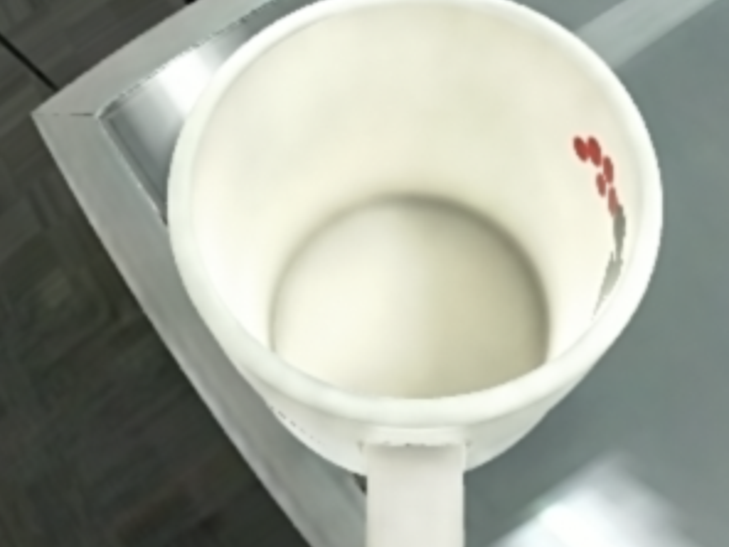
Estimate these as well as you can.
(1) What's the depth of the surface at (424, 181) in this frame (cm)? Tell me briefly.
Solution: Somewhere near 20.3 centimetres.
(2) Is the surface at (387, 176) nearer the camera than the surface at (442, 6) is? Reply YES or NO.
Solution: NO
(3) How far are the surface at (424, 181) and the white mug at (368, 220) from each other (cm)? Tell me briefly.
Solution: Roughly 2.4 centimetres.
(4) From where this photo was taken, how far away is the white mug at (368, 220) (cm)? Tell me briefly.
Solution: It's about 21.2 centimetres away.
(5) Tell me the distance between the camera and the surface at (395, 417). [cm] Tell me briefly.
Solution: It's about 9.1 centimetres away.
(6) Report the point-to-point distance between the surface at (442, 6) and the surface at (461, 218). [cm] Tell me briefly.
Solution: It comes to 9.7 centimetres.
